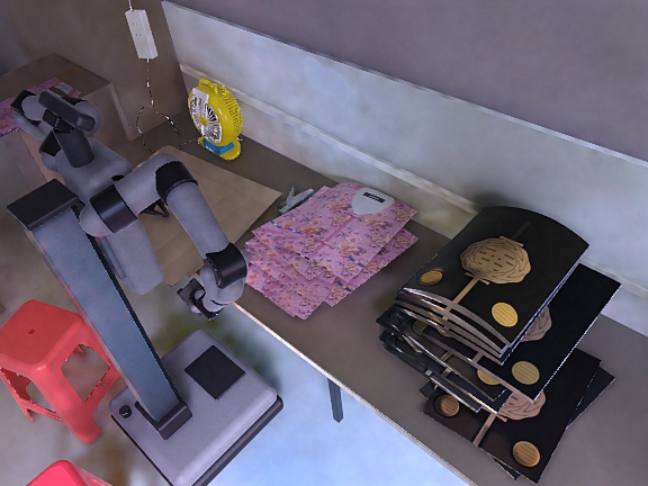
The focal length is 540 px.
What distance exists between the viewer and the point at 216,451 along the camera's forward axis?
6.043 feet

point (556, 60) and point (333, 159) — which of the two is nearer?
point (556, 60)

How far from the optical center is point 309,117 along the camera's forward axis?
1820mm

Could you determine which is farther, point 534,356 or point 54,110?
point 534,356

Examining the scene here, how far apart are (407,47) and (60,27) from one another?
2.116 m

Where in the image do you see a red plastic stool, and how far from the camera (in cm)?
(33, 347), 187.1 cm

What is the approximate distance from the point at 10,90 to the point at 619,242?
280.0cm

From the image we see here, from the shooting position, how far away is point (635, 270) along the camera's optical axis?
131.2 cm

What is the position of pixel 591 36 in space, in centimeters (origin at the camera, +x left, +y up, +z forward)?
(-52.9, 40.9, 108.3)

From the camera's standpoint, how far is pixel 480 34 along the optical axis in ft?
4.063

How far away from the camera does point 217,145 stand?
2.068 meters

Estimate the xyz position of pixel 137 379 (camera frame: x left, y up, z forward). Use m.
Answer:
(0.577, -0.423, 1.641)

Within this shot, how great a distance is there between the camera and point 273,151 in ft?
6.862

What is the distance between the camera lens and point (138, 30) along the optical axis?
1.952 m

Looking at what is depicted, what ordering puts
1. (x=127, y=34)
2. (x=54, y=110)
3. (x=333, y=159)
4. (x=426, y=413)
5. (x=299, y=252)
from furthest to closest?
(x=127, y=34), (x=333, y=159), (x=299, y=252), (x=426, y=413), (x=54, y=110)

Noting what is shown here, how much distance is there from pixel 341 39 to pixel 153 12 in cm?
98.1

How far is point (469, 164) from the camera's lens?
1466 millimetres

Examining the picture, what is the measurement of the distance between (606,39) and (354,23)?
0.649m
